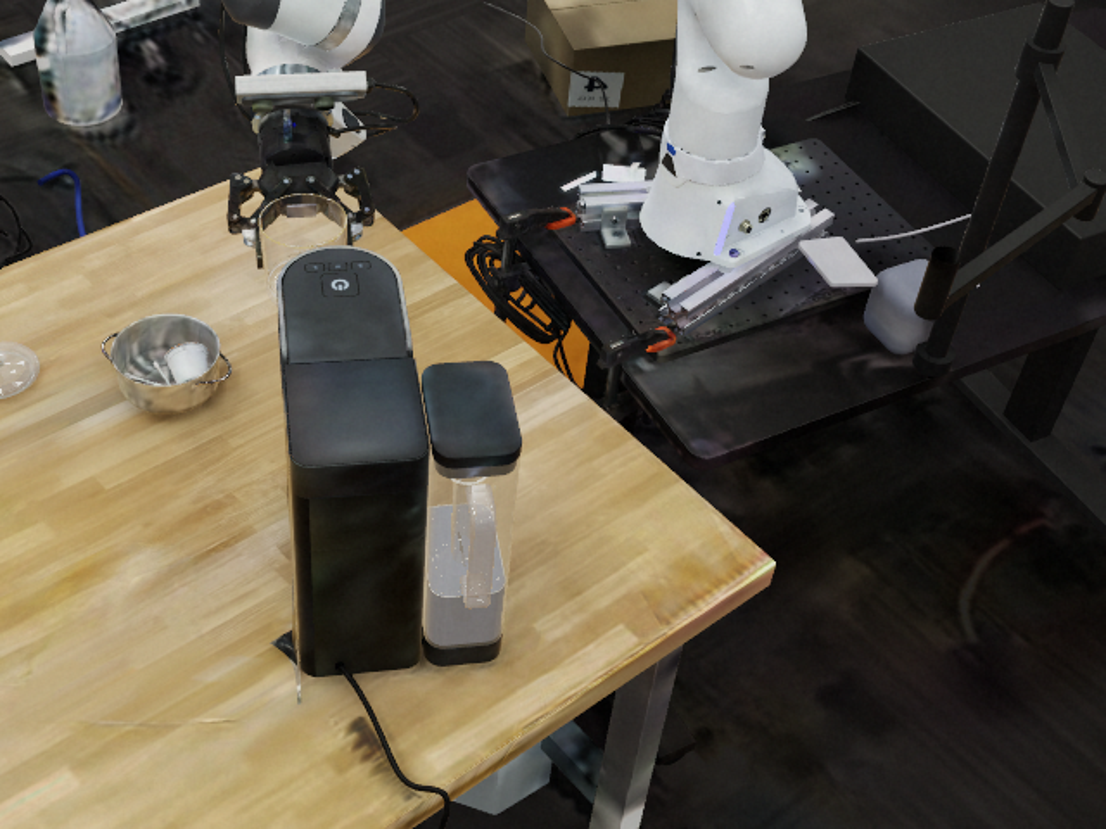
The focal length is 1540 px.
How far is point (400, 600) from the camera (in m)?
1.455
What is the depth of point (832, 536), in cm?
270.1
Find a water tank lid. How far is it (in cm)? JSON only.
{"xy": [470, 417], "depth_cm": 136.2}
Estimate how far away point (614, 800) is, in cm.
209.0
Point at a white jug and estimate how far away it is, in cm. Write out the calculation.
Location: (85, 64)
Edge pixels: (38, 66), (117, 58)
Span in the image = √((117 - 38)² + (66 - 58)²) = 79 px
Real span ≈ 16.3 cm
Distance = focal length × real span / span in the image = 1540 × 16.3 / 79 = 317.7 cm
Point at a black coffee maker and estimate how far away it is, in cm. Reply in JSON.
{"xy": [362, 484], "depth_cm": 133.1}
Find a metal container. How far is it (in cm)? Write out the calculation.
Location: (152, 344)
Edge pixels: (119, 386), (219, 338)
Span in the image = √((219 - 119)² + (386 - 338)²) = 111 px
Real span ≈ 12.3 cm
Distance = focal length × real span / span in the image = 1540 × 12.3 / 111 = 170.6 cm
